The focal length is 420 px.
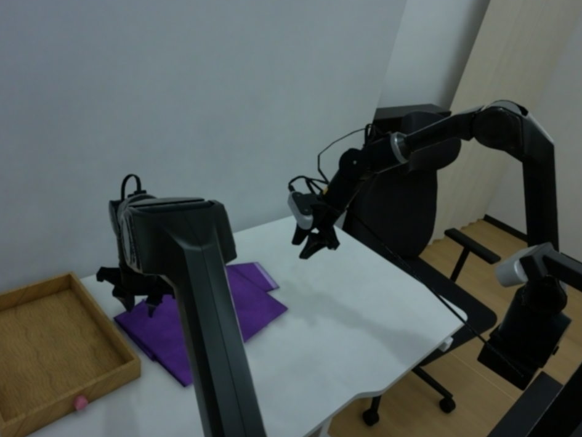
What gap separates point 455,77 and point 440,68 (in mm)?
186

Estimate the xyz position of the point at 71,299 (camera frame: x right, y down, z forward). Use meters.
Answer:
(-0.455, 0.168, 0.883)

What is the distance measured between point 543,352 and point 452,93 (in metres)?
1.796

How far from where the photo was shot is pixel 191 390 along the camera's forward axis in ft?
2.483

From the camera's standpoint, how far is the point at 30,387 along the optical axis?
702 mm

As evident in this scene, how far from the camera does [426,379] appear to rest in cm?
172.9

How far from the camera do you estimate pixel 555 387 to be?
719 millimetres

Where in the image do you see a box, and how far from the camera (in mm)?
(52,318), 831 mm

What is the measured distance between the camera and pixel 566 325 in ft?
2.256

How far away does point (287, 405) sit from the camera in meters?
0.766

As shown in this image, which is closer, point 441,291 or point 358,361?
point 358,361

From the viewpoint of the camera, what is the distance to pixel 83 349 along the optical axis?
78.4 cm

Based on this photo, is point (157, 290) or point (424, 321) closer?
point (157, 290)

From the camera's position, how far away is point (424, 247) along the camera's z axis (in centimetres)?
181.3

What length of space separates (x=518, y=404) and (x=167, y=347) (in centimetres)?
61.4

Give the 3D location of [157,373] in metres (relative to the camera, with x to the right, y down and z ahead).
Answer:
(-0.243, 0.281, 0.774)

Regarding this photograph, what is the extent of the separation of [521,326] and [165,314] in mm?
675

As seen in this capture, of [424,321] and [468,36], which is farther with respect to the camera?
[468,36]
